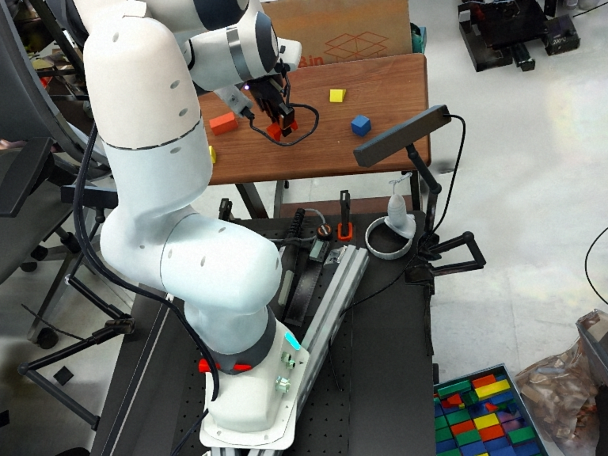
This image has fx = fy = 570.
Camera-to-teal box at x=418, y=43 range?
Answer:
54.5 in
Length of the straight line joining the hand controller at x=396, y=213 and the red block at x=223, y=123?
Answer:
19.8 in
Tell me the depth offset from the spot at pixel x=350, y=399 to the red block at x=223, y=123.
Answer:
14.2 in
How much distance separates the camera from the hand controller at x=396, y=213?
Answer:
41.5 in
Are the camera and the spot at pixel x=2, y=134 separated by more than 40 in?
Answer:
Yes
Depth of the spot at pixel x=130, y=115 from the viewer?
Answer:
21.6 in
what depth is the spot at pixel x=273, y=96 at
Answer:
44.6 in
